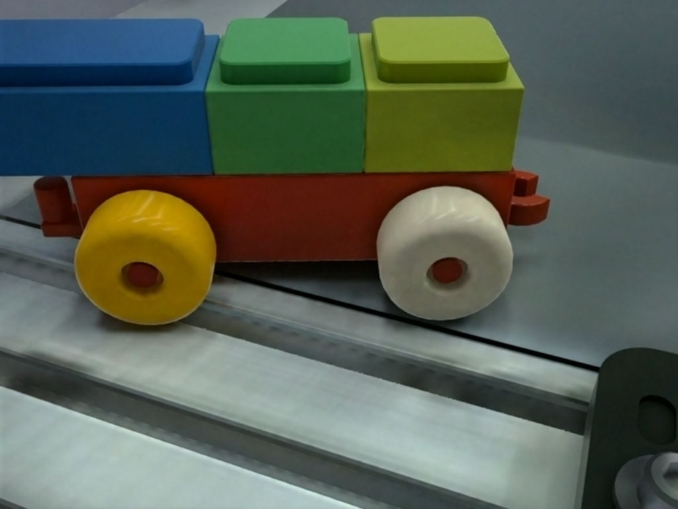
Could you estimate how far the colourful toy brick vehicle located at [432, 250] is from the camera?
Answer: It's roughly 14.8cm from the lens.
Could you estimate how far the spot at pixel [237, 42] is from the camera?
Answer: It's roughly 15.2cm from the lens.
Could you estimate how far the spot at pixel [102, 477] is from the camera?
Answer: It's roughly 12.9cm from the lens.
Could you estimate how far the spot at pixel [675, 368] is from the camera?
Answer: It's roughly 13.0cm from the lens.
